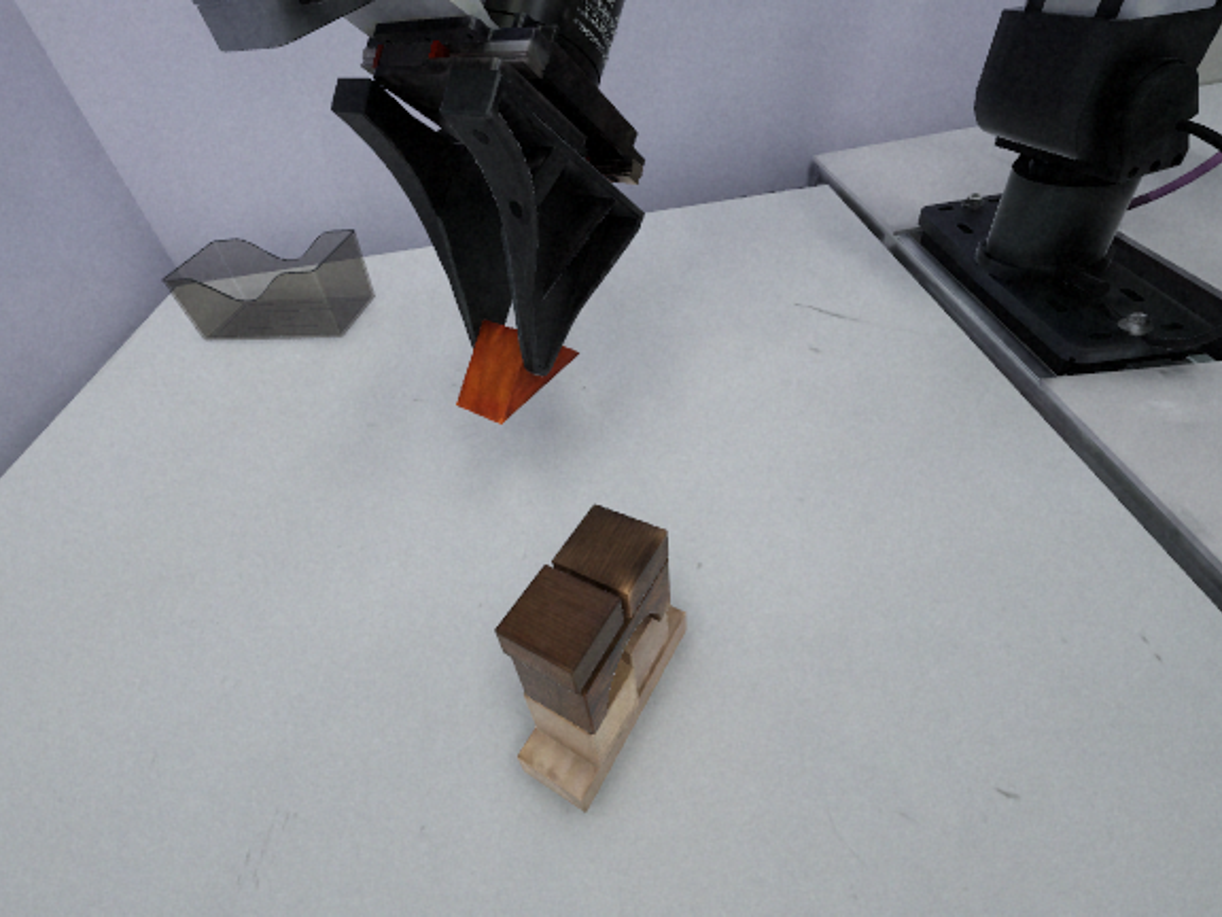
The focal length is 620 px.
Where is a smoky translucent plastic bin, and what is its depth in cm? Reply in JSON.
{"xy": [219, 298], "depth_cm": 54.6}
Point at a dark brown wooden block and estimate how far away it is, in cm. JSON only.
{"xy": [561, 699], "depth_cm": 20.6}
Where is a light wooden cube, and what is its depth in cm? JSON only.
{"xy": [584, 741], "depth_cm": 22.0}
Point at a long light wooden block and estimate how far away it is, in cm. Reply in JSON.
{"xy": [559, 771], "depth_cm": 23.4}
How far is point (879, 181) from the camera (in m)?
0.569
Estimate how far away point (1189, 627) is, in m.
0.246
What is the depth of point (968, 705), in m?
0.240
